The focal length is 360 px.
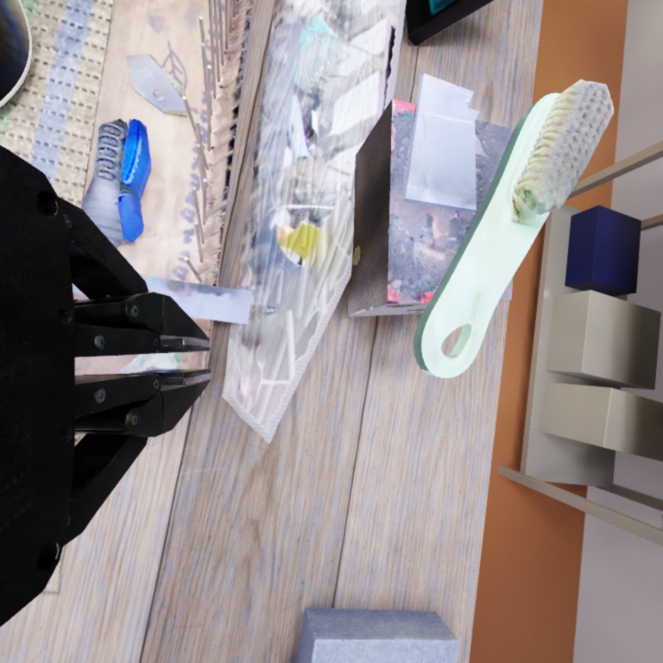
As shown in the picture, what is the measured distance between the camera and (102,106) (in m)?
0.19

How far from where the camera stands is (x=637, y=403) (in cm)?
106.9

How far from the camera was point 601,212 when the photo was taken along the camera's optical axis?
48.68 inches

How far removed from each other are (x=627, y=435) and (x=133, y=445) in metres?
1.34

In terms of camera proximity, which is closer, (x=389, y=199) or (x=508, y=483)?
(x=389, y=199)

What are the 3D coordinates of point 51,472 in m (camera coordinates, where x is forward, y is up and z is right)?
(0.072, -0.028, -0.056)

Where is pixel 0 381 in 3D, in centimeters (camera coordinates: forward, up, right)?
(6.3, -0.9, -5.8)

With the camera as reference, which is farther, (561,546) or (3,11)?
(561,546)

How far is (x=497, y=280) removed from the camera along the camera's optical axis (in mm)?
191

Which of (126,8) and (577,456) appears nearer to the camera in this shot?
(126,8)

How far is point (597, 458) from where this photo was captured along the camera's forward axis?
4.275 ft

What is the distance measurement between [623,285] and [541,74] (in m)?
0.94

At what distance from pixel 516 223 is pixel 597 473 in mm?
1511

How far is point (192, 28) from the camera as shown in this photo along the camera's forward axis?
0.21 metres

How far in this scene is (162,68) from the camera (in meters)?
0.20

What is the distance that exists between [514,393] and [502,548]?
559 mm

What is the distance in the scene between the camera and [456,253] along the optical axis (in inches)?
7.63
